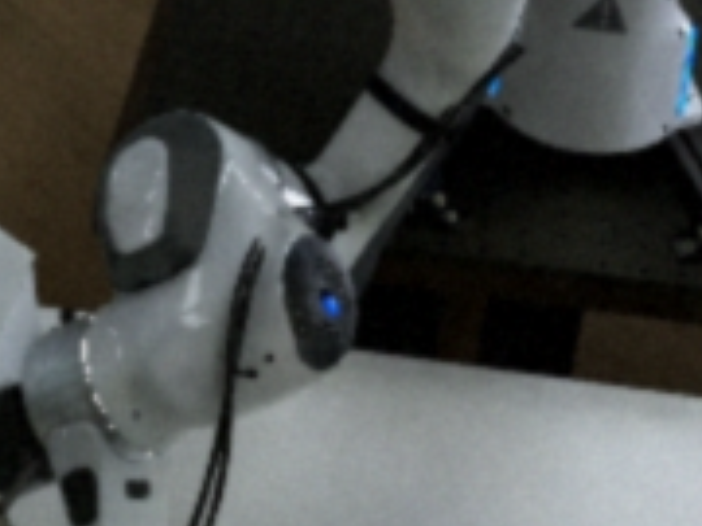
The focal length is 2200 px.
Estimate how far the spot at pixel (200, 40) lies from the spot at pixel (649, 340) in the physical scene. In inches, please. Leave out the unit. 47
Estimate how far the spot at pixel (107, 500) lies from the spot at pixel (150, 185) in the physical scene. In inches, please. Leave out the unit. 7
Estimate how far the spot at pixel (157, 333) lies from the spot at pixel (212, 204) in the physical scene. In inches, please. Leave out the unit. 3
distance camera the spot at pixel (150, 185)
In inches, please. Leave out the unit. 47
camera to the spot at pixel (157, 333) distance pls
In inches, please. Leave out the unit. 46
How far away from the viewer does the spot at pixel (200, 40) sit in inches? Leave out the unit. 74
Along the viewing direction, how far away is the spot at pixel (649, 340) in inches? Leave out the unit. 115
